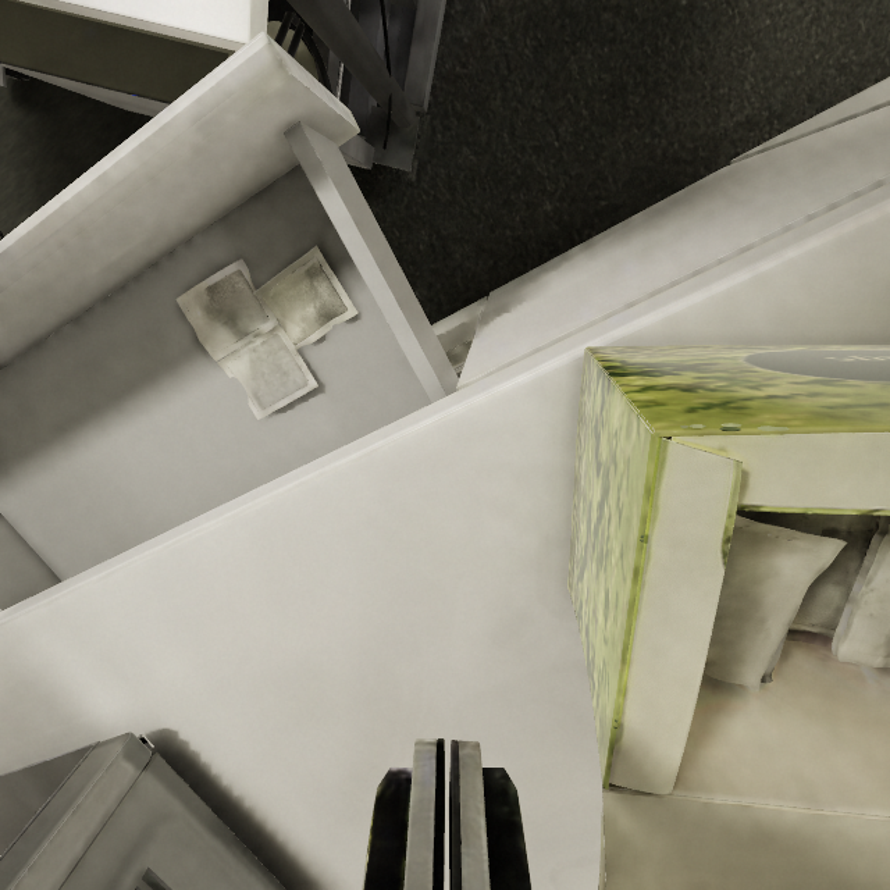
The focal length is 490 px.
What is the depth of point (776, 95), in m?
0.900
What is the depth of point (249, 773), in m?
0.378
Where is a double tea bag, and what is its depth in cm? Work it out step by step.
Position in the image: (269, 352)
Edges: (208, 278), (284, 405)
Span in pixels = sqrt((284 - 208)^2 + (405 - 278)^2) = 148 px
Actual span: about 12.6 cm
Distance from the camera = focal length * actual span / span in pixels = 490 * 12.6 / 148 = 41.7 cm
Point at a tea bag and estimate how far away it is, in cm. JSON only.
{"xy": [305, 298], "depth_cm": 42.0}
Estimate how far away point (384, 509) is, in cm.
27.6
